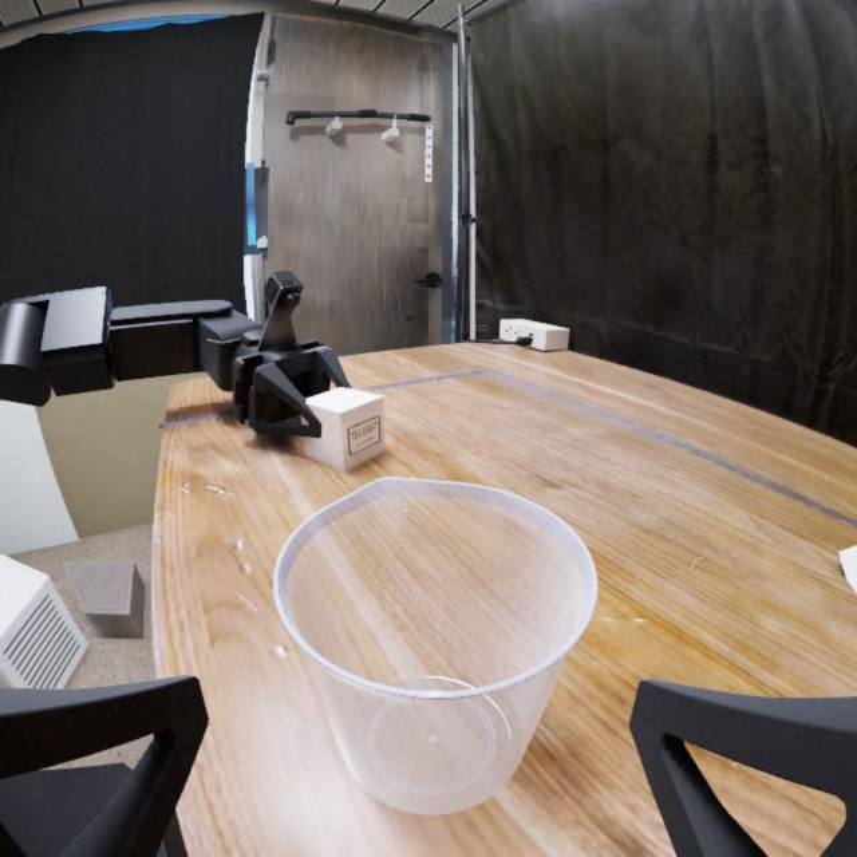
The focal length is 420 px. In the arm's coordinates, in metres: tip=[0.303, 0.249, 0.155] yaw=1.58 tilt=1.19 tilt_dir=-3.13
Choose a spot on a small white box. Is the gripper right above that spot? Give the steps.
Small white box: pixel (348, 439)
Where the gripper would land: (419, 810)
Error right in the picture ≈ -0.062 m
Error up in the picture ≈ 0.260 m
Picture right, in the arm's axes = (cos(yaw), sin(yaw)) = (cos(1.58), sin(1.58)) = (-0.009, 1.000)
Picture up, in the arm's axes = (-sin(yaw), cos(yaw)) = (-1.000, -0.009)
Move = error right × picture right + error up × picture up = -0.062 × (-0.009, 1.000) + 0.260 × (-1.000, -0.009) = (-0.259, -0.064) m
Goal = tip + move = (0.303, 0.249) + (-0.259, -0.064) = (0.044, 0.185) m
Distance to move = √((-0.259)² + (-0.064)²) = 0.267 m
Lined up (within 0.02 m)? 0.267 ≥ 0.02, so no
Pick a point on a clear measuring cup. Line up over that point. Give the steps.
Clear measuring cup: pixel (414, 662)
Where the gripper would land: (419, 810)
Error right in the picture ≈ -0.003 m
Error up in the picture ≈ 0.065 m
Picture right, in the arm's axes = (cos(yaw), sin(yaw)) = (cos(1.58), sin(1.58)) = (-0.009, 1.000)
Picture up, in the arm's axes = (-sin(yaw), cos(yaw)) = (-1.000, -0.009)
Move = error right × picture right + error up × picture up = -0.003 × (-0.009, 1.000) + 0.065 × (-1.000, -0.009) = (-0.065, -0.004) m
Goal = tip + move = (0.303, 0.249) + (-0.065, -0.004) = (0.238, 0.245) m
Distance to move = √((-0.065)² + (-0.004)²) = 0.065 m
Lined up before the move (within 0.02 m)? 0.065 ≥ 0.02, so no
